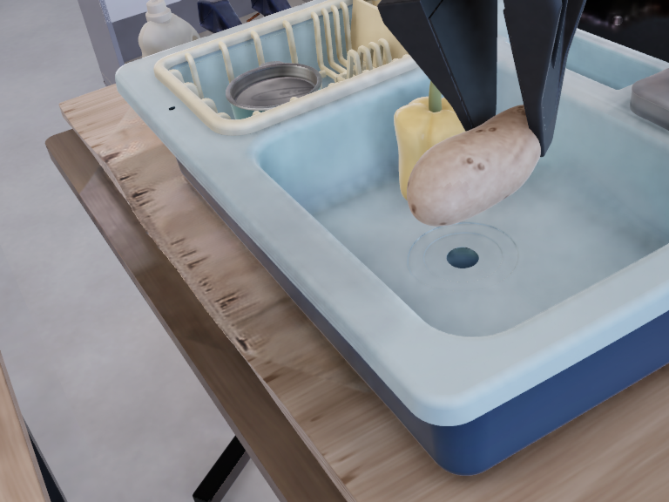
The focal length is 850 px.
Input: Estimate, in the real 3D scene, the distance from the potato at (510, 150) to the yellow dish rack at (375, 45).
A: 3.8 cm B: 26.4 cm C: 7.2 cm D: 13.8 cm
Output: B
Input: Out of the yellow dish rack at (375, 45) and the point at (513, 325), which is closer in?
A: the point at (513, 325) B: the yellow dish rack at (375, 45)
Output: A
Input: I'd like the distance from the camera to the point at (530, 89).
A: 33.0 cm B: 62.4 cm
Output: A
